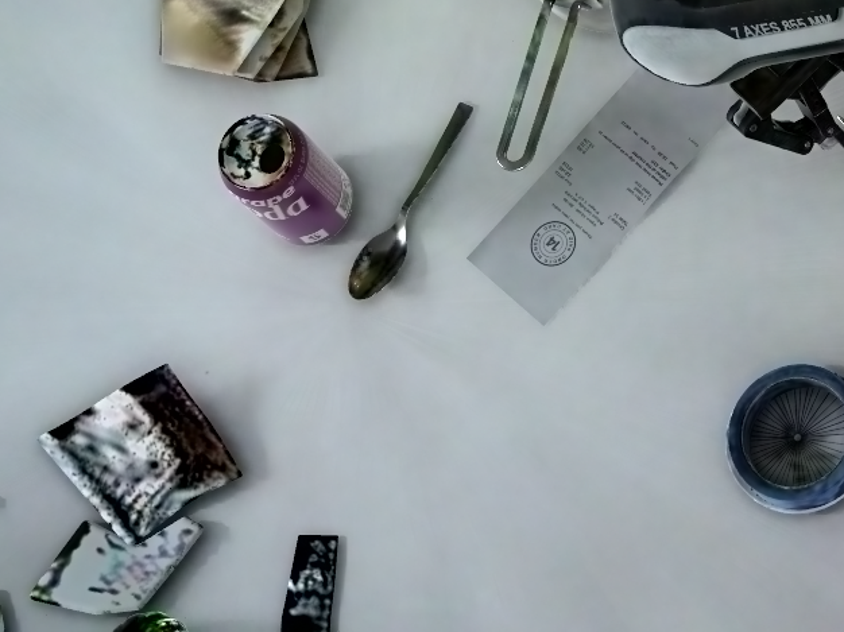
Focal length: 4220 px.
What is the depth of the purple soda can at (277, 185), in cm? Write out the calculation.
Physical size ≈ 6.5 cm
Edge pixels: (252, 212), (317, 145)
Apparent size = √((317 - 252)² + (212 - 145)²) = 93 px
Distance from the camera = focal length · physical size / apparent size = 4220 · 6.5 / 93 = 294.9 cm
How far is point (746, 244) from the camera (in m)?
2.938
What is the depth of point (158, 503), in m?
2.975
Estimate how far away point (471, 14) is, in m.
3.052
